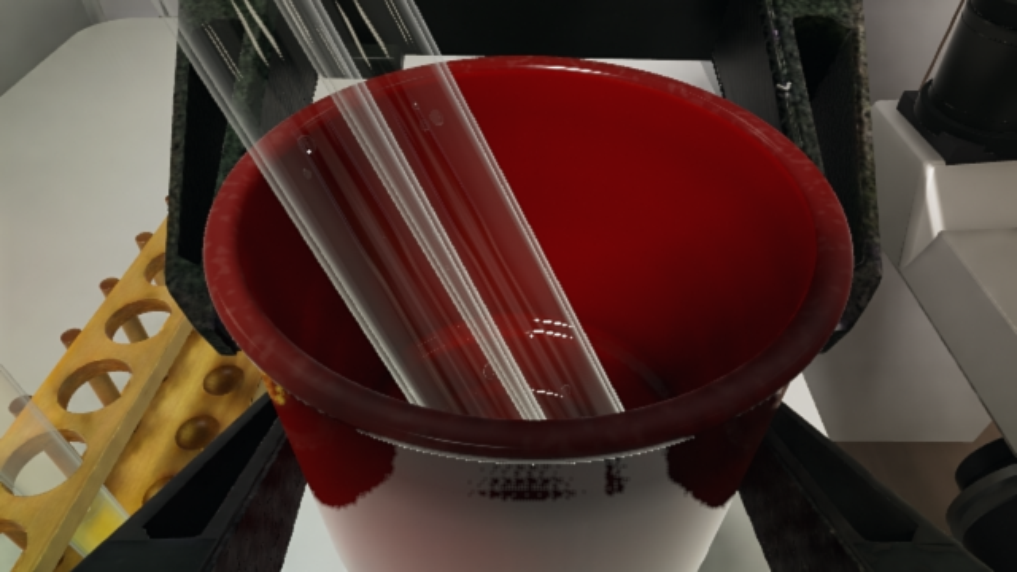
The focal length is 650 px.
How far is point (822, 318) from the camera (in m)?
0.068
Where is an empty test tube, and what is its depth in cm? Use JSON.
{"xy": [278, 80], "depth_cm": 7.6}
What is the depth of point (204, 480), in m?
0.097
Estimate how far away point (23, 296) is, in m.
0.365
